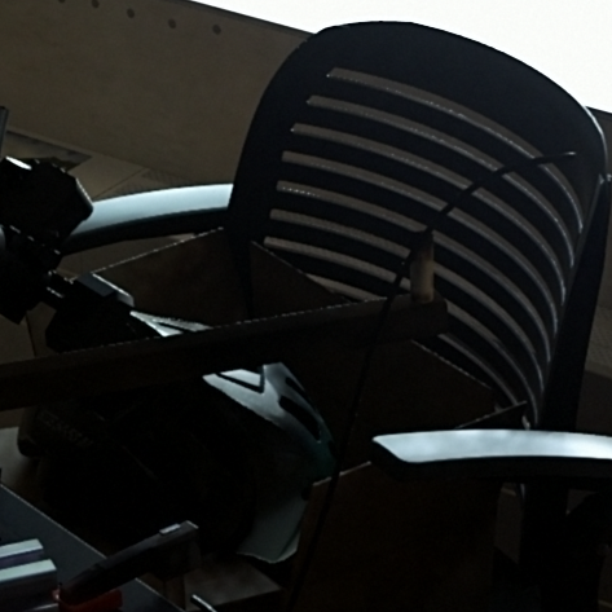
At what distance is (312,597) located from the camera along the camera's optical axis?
2763 mm

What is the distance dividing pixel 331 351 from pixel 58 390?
0.464ft

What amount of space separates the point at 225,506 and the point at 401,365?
0.766 feet

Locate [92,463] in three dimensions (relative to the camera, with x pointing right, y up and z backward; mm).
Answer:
(-161, -119, -2717)

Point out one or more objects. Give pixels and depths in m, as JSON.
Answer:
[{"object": "grey cable", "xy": [198, 603], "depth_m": 2.424}, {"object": "black office chair", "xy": [496, 87], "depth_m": 2.879}]

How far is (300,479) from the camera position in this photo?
2.78m

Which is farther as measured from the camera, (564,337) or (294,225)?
(294,225)

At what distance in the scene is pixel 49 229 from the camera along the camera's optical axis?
102.63 inches

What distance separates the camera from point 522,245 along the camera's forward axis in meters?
2.84

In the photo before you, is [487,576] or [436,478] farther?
[487,576]

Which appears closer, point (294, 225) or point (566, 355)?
point (566, 355)

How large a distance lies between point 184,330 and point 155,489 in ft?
0.48

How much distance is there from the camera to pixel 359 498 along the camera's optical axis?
272.3 centimetres

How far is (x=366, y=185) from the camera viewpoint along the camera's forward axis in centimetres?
297.7

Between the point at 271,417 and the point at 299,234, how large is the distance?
302 millimetres

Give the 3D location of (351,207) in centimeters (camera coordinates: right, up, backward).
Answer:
(3.7, 8.1, -299.0)

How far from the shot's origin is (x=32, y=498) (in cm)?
279.9

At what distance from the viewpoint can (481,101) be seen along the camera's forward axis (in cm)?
289.4
